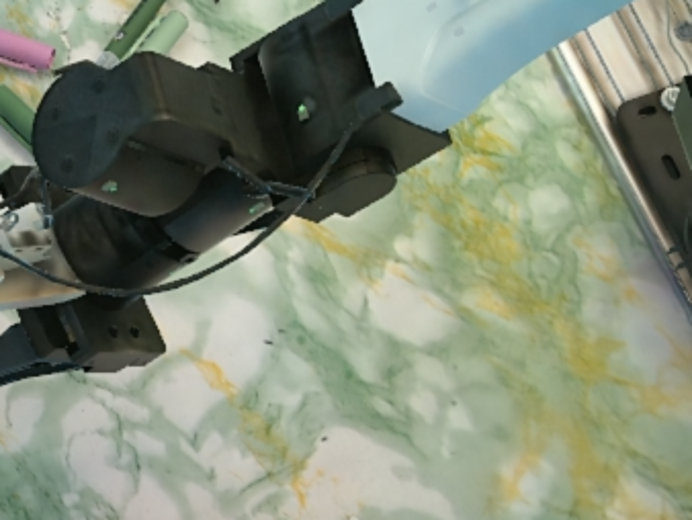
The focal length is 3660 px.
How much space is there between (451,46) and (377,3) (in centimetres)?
4.5

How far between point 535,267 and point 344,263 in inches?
3.99

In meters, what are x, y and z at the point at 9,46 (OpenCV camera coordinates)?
(-0.179, -0.114, 1.946)

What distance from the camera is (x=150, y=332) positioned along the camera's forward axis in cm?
174.7

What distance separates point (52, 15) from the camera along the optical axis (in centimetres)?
197.2

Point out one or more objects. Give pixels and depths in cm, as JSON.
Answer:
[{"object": "pink pen cap", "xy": [9, 44], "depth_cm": 194.6}, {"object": "light green pen cap", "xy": [175, 23], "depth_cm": 196.3}]

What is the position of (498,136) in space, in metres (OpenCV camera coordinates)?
(0.082, -0.067, 1.970)

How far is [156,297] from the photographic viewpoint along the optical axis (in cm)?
190.5

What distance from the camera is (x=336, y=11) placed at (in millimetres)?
1645

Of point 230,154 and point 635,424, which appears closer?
point 230,154

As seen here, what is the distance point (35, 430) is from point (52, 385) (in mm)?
27

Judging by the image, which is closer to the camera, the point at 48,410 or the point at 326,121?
the point at 326,121

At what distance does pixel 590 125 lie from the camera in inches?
77.91

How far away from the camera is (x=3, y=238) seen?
1669 millimetres

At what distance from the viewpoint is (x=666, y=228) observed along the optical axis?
6.411ft

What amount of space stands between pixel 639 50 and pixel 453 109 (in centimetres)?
38.1

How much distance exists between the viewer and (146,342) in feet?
5.706
